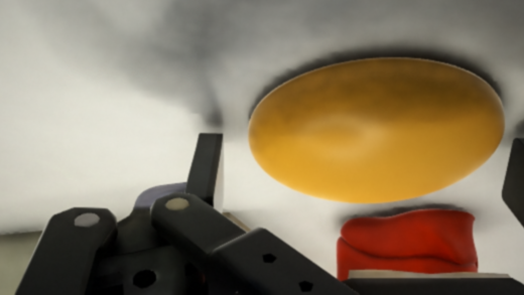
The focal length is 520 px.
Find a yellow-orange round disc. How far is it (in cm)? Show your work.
Pixel: (354, 154)
Opposite edges: (248, 130), (504, 130)
Size in pixels = 504 - 248 = 256 px
Physical size: about 6.7 cm
Depth = focal length * physical size / size in pixels = 520 * 6.7 / 256 = 13.6 cm
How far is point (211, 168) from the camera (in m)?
0.134
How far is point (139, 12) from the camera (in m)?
0.115
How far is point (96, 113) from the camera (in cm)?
15.4
